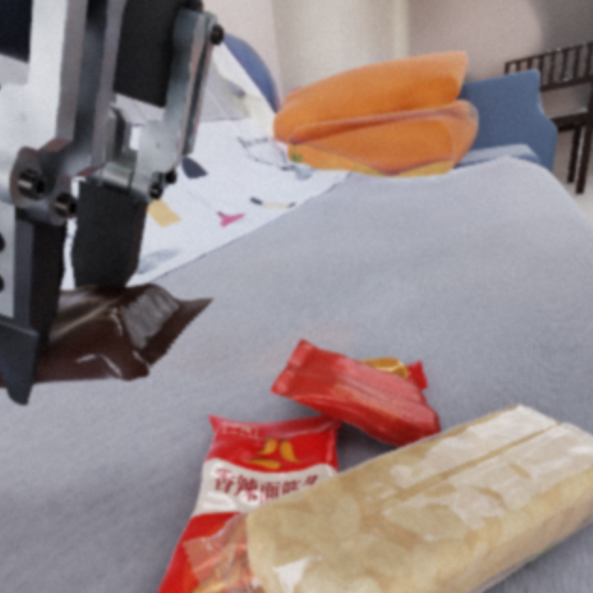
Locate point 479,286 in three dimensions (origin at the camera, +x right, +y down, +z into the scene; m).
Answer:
(0.127, 0.004, 0.344)

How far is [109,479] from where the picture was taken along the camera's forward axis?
6.55 inches

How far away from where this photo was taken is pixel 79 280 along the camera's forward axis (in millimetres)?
150

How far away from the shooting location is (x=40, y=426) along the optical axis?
0.21 meters

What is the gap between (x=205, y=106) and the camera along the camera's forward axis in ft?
3.32

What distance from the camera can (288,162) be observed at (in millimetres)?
1152

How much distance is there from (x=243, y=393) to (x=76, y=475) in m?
0.09

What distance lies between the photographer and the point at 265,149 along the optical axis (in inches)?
44.51

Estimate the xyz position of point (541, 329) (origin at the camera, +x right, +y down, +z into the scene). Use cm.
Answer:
(13.4, 2.8, 26.5)

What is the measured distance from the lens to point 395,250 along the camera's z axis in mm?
487

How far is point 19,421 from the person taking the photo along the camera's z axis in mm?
221

